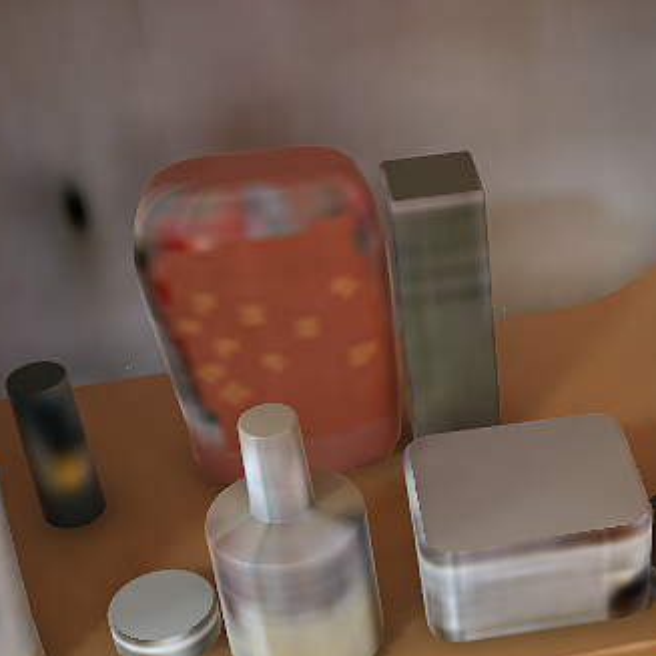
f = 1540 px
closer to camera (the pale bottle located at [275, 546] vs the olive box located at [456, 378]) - the pale bottle
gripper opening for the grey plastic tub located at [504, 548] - 9 centimeters
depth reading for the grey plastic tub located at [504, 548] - 58 centimeters
